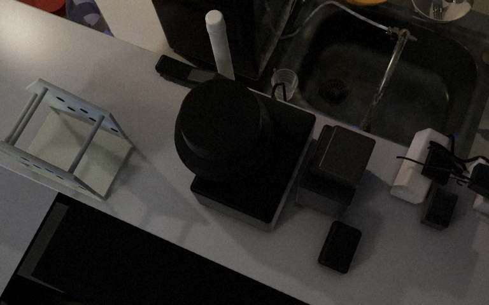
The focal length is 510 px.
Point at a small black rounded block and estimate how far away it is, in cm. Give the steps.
Pixel: (341, 249)
Edge pixels: (330, 271), (348, 224)
Size in the image = √((348 - 330)² + (271 - 224)²) = 50 px
Actual size ≈ 9.5 cm
Depth = focal length × actual size / size in the image = 510 × 9.5 / 50 = 96.9 cm
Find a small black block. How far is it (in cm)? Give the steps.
Pixel: (441, 220)
Edge pixels: (432, 228), (445, 190)
Size in the image = √((445 - 432)² + (228 - 190)²) = 40 px
Actual size ≈ 7.8 cm
Depth = focal length × actual size / size in the image = 510 × 7.8 / 40 = 99.5 cm
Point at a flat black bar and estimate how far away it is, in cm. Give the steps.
Pixel: (172, 70)
Edge pixels: (188, 84), (194, 66)
Size in the image = √((194 - 188)² + (84 - 66)²) = 19 px
Actual size ≈ 4.1 cm
Depth = focal length × actual size / size in the image = 510 × 4.1 / 19 = 110.1 cm
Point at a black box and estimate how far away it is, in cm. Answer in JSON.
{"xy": [319, 179], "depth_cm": 90.5}
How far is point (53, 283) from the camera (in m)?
1.366
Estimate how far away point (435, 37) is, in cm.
145.5
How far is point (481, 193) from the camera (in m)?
0.953
